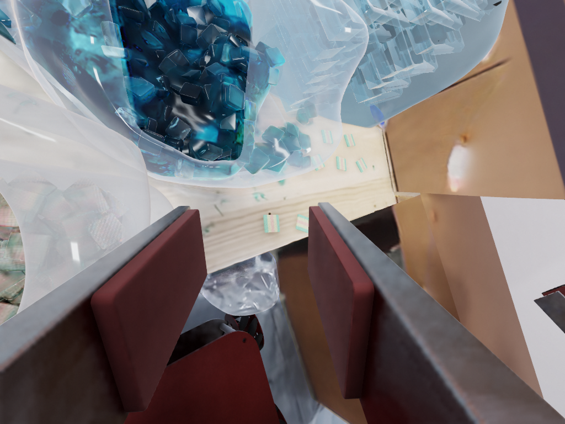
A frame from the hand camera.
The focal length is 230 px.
**Question:** What is the full left/right, up/down, forward/back move of the jaws toward point (161,122), in mm? Count right and up and forward as positive.
**Answer:** -86, 43, 145

**Question:** Which do the jaws come closer to, point (235,135) or point (189,33)?
**Answer:** point (235,135)

